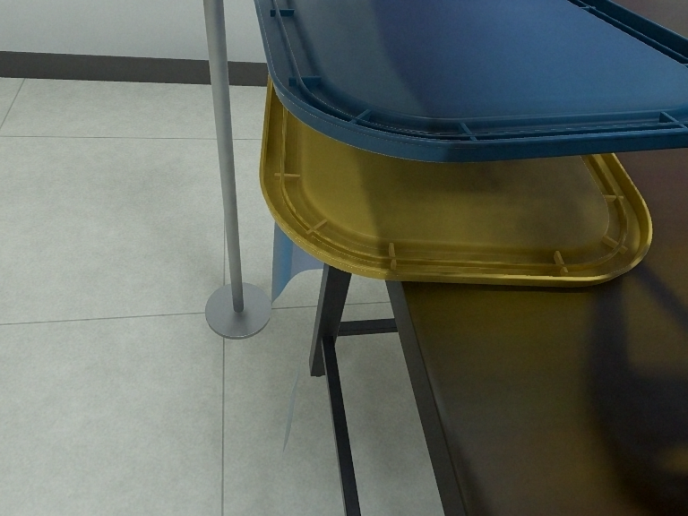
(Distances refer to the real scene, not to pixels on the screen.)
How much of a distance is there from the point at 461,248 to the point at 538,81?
0.065 meters

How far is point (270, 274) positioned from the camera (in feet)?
3.539

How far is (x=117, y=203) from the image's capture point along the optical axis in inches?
45.44

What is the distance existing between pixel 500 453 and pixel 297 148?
14.7cm

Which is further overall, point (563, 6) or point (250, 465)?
point (250, 465)

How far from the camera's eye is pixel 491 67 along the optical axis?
0.534 ft

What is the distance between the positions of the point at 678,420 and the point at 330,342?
0.664 m

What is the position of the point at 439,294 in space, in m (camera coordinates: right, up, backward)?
(0.035, -0.013, -0.171)

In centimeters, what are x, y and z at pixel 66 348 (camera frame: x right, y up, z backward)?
(-54.2, -17.6, -90.4)

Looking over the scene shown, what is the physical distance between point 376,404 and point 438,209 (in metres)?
0.786

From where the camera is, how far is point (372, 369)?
960 mm

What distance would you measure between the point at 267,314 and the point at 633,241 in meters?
0.856

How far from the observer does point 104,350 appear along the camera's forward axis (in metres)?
0.911

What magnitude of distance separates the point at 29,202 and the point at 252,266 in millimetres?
568

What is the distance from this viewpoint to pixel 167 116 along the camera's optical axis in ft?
4.583

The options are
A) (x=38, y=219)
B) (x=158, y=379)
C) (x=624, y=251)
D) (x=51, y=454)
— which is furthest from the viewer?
(x=38, y=219)

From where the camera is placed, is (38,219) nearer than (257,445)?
No

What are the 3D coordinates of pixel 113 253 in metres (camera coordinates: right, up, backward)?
(-0.527, 0.009, -1.058)

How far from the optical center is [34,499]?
0.740 metres

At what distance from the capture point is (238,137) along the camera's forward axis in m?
1.379

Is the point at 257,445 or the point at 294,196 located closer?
the point at 294,196

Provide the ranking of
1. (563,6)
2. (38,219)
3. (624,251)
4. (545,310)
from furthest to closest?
(38,219) → (563,6) → (624,251) → (545,310)

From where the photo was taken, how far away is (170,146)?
131.4 centimetres
